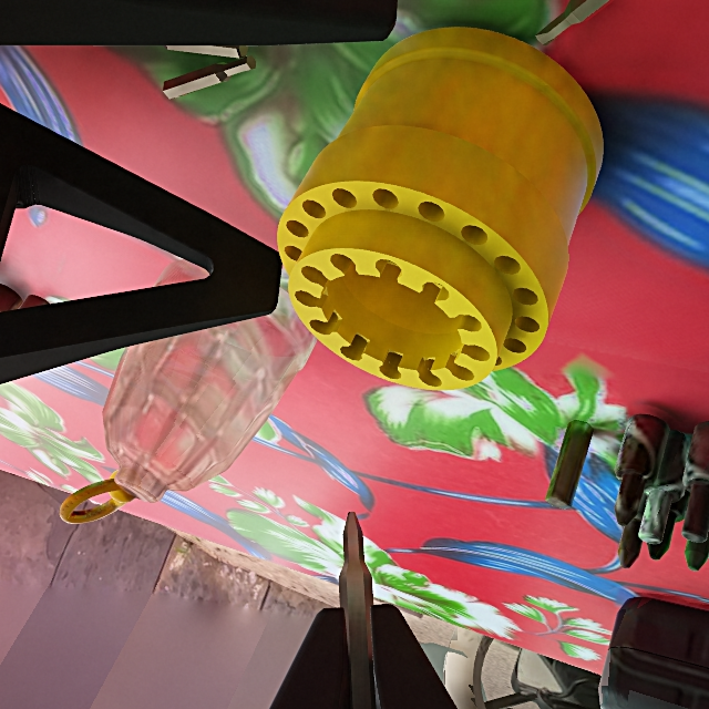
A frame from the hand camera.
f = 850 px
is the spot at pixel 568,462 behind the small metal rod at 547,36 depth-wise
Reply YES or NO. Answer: YES
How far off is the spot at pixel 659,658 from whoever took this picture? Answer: Around 31.0 cm
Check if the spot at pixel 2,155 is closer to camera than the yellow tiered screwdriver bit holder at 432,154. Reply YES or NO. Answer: NO
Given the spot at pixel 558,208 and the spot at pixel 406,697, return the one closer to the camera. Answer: The spot at pixel 406,697
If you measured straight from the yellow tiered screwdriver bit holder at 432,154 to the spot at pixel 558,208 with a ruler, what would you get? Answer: Around 2.6 cm
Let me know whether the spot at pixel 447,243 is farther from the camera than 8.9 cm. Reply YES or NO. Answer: YES
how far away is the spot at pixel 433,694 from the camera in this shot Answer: Around 8.0 cm
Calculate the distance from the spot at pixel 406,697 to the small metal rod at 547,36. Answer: Around 10.9 cm
